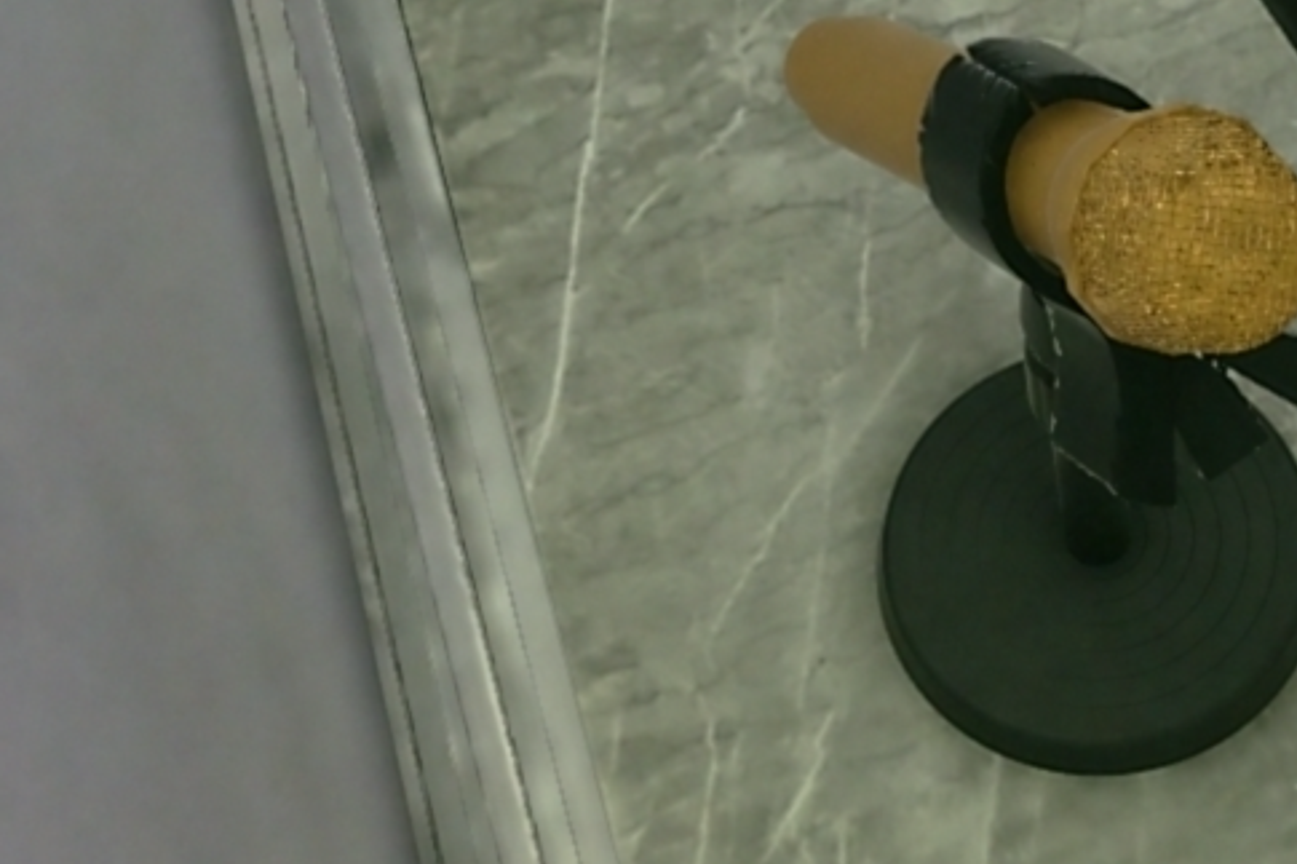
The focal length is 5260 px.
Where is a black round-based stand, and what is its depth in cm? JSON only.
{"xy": [1060, 584], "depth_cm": 129.0}
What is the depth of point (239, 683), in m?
1.09
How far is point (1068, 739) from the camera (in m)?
1.28
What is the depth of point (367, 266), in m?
1.38
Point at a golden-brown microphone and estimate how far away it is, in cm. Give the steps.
Position in the image: (1143, 242)
Edge pixels: (1161, 352), (1167, 104)
Apparent size = sqrt((1167 - 1161)**2 + (352 - 104)**2) = 248 px
Real size ~ 4.9 cm
Depth = focal length * real size / apparent size = 5260 * 4.9 / 248 = 103.9 cm
